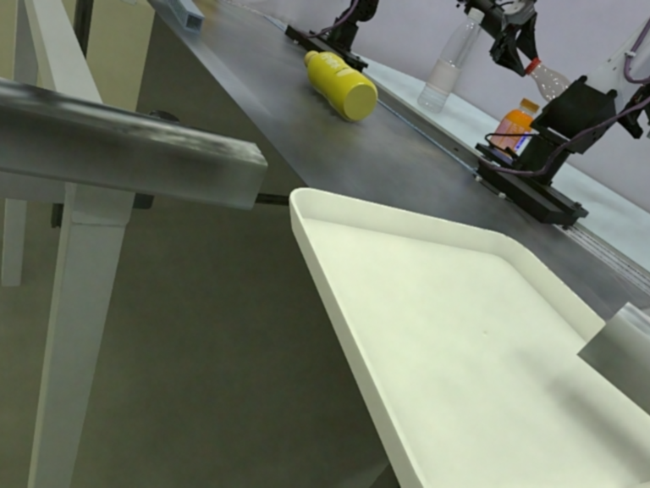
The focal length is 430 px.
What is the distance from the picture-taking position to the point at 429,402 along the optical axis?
19.9cm

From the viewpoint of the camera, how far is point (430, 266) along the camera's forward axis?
31.8 centimetres

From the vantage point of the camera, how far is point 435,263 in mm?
325

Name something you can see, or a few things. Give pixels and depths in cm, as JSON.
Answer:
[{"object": "clear bottle", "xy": [459, 40], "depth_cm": 92.9}]

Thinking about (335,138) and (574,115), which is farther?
(574,115)

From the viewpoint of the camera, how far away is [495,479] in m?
0.176

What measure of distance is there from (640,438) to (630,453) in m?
0.023

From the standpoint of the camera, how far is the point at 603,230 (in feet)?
2.319

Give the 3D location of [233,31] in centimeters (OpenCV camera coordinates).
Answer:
(-16.7, -39.0, 79.5)

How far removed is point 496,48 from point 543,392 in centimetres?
98.2

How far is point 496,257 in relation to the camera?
39.0 cm

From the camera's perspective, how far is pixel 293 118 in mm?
500

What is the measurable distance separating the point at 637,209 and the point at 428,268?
1.151 meters

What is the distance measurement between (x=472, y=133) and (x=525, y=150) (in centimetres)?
38.0

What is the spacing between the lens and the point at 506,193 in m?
0.617

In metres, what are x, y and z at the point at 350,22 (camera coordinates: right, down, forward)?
(0.062, -0.516, 0.993)

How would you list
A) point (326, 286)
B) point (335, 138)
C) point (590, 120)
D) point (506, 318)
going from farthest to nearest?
point (590, 120)
point (335, 138)
point (506, 318)
point (326, 286)

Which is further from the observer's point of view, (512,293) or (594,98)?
(594,98)
